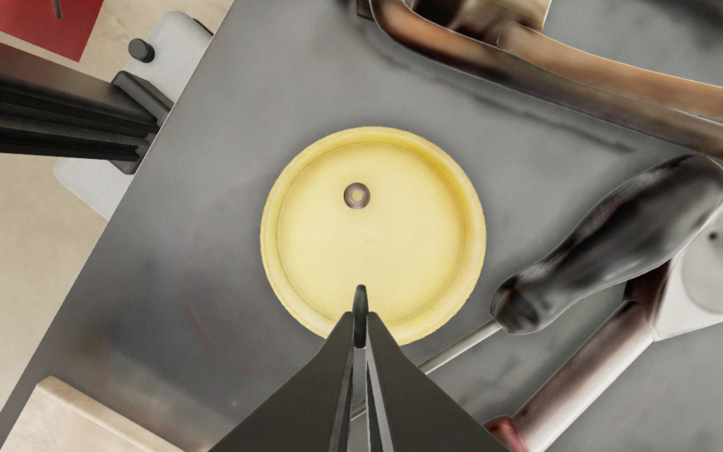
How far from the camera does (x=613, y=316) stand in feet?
0.504

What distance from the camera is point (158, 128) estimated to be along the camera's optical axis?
657mm

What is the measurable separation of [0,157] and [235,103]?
1237mm

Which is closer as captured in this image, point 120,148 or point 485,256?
point 485,256

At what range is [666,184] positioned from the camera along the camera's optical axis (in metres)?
0.130

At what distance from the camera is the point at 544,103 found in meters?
0.151

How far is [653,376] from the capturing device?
16.7 cm

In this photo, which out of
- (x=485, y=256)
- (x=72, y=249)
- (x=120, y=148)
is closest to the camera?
(x=485, y=256)

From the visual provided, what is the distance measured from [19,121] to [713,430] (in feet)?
2.199

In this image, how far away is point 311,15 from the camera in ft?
0.484

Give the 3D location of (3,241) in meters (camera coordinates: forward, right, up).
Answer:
(0.988, -1.008, -0.043)

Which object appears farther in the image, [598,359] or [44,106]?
[44,106]

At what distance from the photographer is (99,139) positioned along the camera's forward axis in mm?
549

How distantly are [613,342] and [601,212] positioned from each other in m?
0.056

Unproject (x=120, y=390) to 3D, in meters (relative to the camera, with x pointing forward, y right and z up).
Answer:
(0.172, -0.118, -0.081)

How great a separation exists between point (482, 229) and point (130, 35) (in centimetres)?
112.0

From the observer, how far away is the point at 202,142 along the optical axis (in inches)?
6.11
